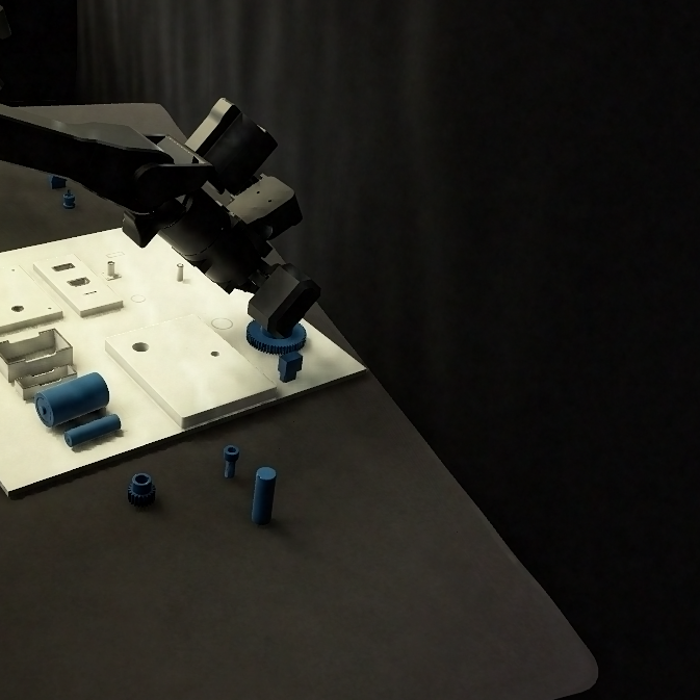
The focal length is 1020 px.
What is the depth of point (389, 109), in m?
1.674
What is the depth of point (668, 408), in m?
1.152
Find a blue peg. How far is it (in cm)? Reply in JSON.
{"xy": [267, 476], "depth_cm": 81.5}
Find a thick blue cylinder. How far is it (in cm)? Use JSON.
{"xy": [80, 400], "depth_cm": 90.5}
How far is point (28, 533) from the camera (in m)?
0.804
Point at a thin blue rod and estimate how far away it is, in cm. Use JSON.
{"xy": [91, 433], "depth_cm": 89.0}
